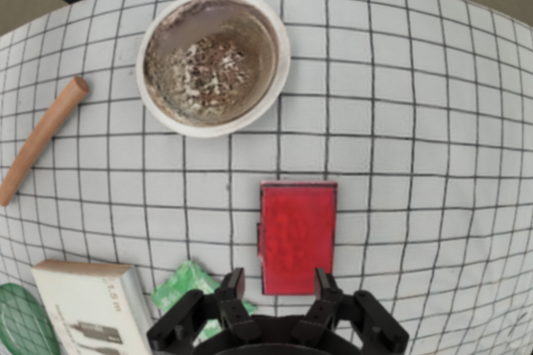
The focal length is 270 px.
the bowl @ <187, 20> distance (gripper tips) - 24.6 cm.
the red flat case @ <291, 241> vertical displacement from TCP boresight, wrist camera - 1.6 cm up.
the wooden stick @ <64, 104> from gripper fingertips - 29.0 cm.
